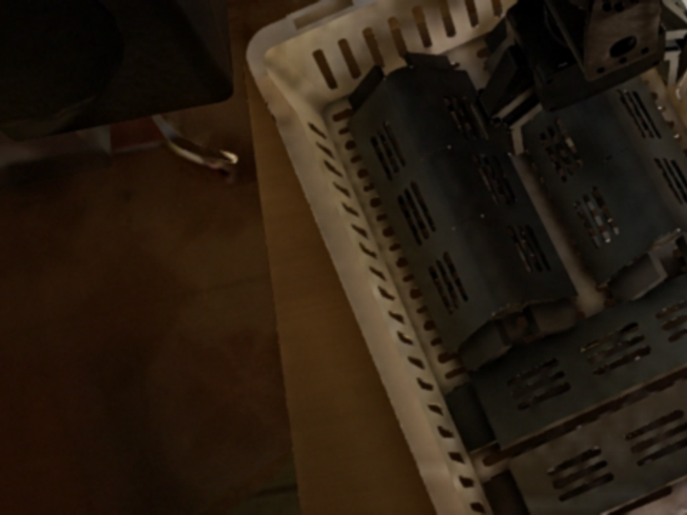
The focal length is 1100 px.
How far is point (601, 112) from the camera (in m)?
0.708
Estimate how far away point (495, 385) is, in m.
0.692
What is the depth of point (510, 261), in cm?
68.9
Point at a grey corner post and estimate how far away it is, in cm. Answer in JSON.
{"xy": [614, 138], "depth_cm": 70.1}
